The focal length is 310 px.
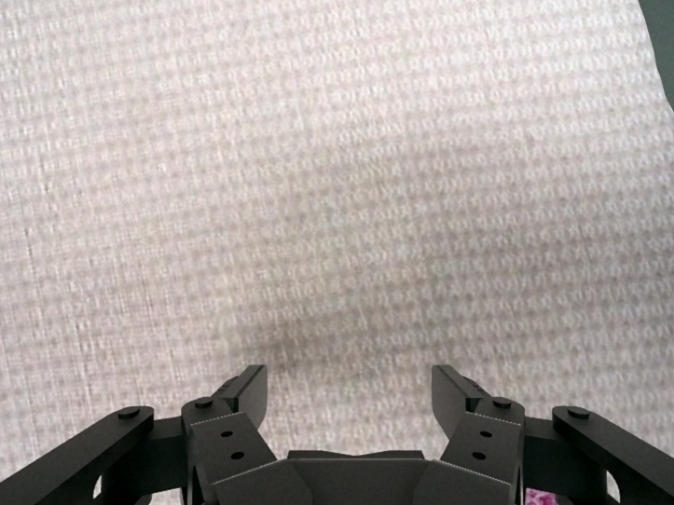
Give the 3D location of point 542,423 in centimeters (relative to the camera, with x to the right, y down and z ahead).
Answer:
(6.0, 5.1, 8.9)

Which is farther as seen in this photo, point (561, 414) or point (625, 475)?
point (561, 414)

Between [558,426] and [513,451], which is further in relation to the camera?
[558,426]

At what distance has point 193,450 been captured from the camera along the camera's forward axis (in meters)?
0.066

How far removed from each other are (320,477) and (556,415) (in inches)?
2.66

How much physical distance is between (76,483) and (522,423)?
4.01 inches

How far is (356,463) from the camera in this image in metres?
0.065

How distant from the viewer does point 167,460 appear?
0.273ft

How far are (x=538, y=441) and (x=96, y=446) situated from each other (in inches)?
4.32

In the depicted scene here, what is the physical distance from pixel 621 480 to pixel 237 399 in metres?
0.099

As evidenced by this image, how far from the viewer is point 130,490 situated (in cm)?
8.0

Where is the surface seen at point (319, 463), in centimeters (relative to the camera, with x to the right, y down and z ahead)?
(-0.4, 4.6, 6.5)

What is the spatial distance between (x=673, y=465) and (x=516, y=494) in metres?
0.032

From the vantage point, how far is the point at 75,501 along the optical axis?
62 mm

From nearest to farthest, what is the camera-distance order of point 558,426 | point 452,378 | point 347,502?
1. point 347,502
2. point 558,426
3. point 452,378

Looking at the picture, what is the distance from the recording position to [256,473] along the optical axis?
0.164ft

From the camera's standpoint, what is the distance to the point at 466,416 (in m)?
0.073

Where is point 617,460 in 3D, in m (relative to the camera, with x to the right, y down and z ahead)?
(0.060, 0.046, 0.064)

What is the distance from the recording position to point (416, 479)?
60mm

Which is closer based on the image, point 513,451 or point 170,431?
point 513,451

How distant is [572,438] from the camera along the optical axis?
77mm

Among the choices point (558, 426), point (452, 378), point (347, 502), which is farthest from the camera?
point (452, 378)
